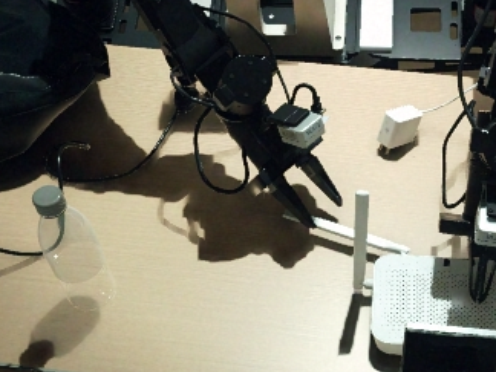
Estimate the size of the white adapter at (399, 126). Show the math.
Physical span ≈ 6.3 cm
Opposite edges: (392, 148), (406, 105)
Apparent span = √((406 - 392)² + (148 - 105)²) = 45 px
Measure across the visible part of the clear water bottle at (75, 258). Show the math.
Physical span ≈ 5.6 cm
Opposite edges: (52, 270), (100, 246)
Apparent span = √((100 - 52)² + (270 - 246)²) = 54 px
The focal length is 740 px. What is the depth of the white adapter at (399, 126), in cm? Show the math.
Distance from the camera = focal length · physical span / apparent span = 740 · 6.3 / 45 = 103.6 cm
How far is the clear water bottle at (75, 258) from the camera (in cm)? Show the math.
Distance from the camera = focal length · physical span / apparent span = 740 · 5.6 / 54 = 76.7 cm
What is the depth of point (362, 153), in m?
1.02
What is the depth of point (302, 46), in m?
1.21
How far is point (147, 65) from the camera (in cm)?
113.4
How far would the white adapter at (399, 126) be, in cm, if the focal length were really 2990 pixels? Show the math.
Distance from the camera = focal length · physical span / apparent span = 2990 · 6.3 / 45 = 418.6 cm
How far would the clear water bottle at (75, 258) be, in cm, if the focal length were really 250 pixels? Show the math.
Distance from the camera = focal length · physical span / apparent span = 250 · 5.6 / 54 = 25.9 cm
